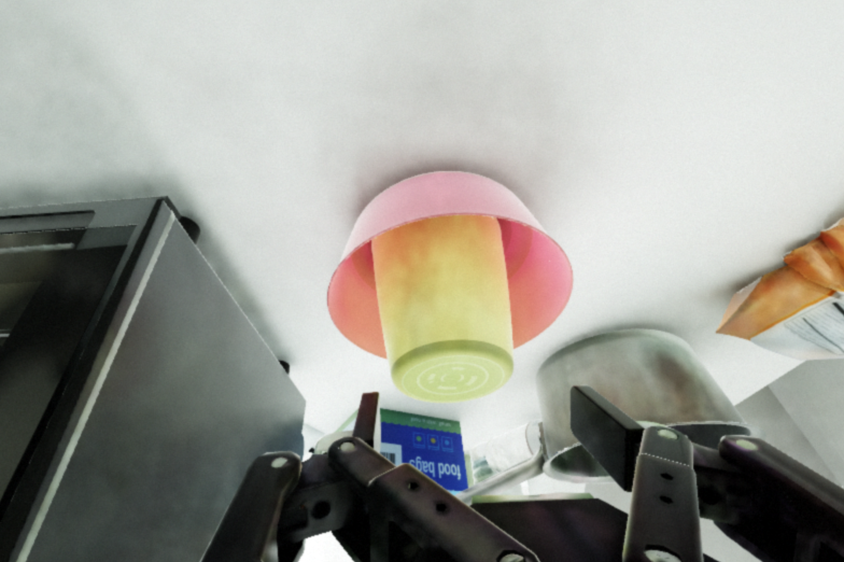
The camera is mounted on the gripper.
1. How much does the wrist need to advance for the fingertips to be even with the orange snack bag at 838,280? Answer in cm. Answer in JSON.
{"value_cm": 4.6}
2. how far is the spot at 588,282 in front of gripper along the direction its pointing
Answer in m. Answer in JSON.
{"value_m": 0.084}
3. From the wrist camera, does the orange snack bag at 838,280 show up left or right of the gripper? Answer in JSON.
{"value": "right"}
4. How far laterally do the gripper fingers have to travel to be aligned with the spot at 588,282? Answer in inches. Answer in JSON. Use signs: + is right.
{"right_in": 3.9}
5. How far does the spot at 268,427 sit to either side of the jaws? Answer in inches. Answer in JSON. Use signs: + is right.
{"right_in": -4.7}
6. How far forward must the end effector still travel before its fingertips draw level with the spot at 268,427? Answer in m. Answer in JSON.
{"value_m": 0.075}
